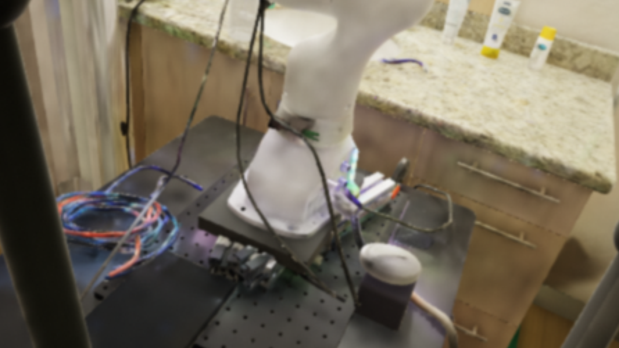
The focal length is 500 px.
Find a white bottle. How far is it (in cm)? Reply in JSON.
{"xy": [541, 57], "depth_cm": 131.4}
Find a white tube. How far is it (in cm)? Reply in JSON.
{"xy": [500, 22], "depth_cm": 132.2}
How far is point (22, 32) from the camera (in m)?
1.397
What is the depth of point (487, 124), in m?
1.022
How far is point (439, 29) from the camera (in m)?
1.495
